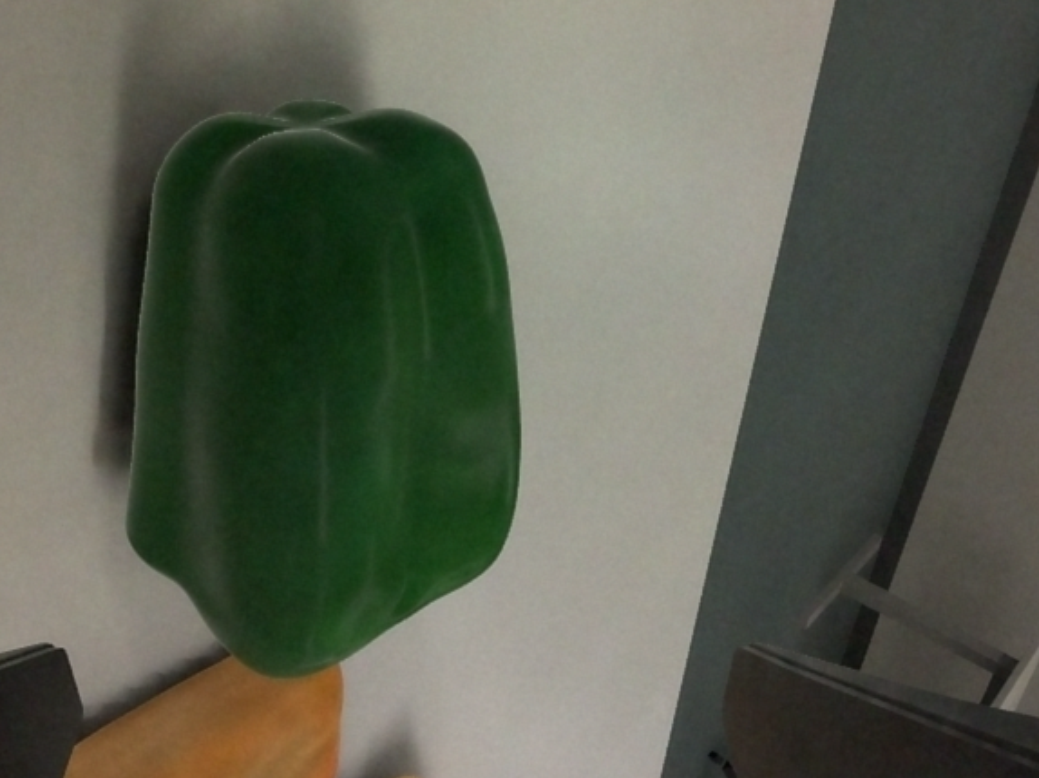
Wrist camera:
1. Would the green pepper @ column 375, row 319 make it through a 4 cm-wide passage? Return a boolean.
False
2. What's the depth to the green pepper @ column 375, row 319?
16.2 cm.
